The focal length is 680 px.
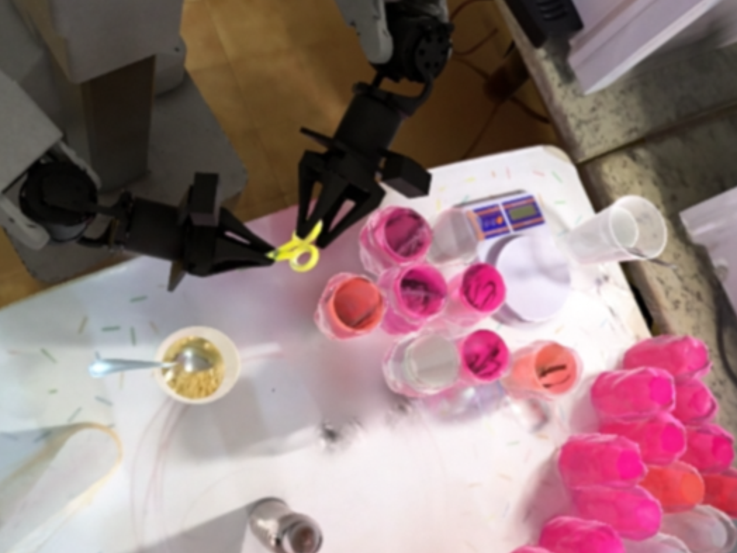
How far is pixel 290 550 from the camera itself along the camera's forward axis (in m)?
0.751

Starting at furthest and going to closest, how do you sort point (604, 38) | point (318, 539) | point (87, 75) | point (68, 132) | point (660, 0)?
point (68, 132), point (604, 38), point (660, 0), point (87, 75), point (318, 539)

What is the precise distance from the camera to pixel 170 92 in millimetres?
1507

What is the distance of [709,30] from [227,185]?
3.177ft

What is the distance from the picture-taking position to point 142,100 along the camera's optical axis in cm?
112.3

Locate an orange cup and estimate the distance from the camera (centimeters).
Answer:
[350, 311], 103.1 centimeters

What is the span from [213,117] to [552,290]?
0.847 m

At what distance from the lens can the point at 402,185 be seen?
62.9 centimetres

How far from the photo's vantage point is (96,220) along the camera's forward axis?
1393 millimetres

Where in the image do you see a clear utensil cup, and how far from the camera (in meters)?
(602, 242), 1.108 meters

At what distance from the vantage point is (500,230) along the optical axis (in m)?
1.146

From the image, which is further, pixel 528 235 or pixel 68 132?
pixel 68 132

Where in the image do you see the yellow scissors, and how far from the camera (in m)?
[301,248], 0.709 m

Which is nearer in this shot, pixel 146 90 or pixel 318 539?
pixel 318 539

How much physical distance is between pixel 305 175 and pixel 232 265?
0.127 meters

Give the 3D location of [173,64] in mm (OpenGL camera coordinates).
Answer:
(-402, 438, -1413)

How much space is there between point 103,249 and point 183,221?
2.679 feet

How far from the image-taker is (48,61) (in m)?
1.225

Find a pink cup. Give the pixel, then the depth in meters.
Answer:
(464, 284), 1.082 meters

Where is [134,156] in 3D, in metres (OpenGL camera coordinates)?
(-0.455, 0.232, -1.323)

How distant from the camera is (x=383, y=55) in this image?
668 millimetres
